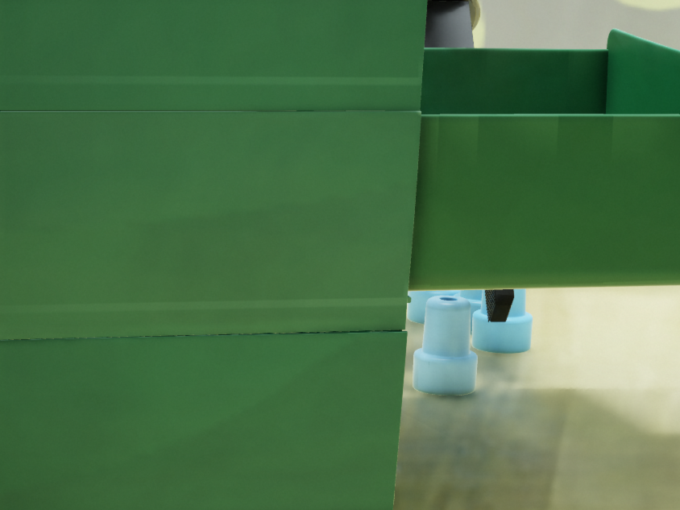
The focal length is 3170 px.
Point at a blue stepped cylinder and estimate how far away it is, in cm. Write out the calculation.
Pixel: (458, 372)
Endpoints: (444, 395), (448, 295)
Apparent size = sqrt((448 - 444)^2 + (395 - 295)^2) = 100 px
Actual size: about 4.2 cm
Depth = focal length * actual size / apparent size = 3170 * 4.2 / 100 = 133.1 cm
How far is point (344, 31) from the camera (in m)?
1.058
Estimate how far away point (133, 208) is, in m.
1.044
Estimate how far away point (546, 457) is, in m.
1.207
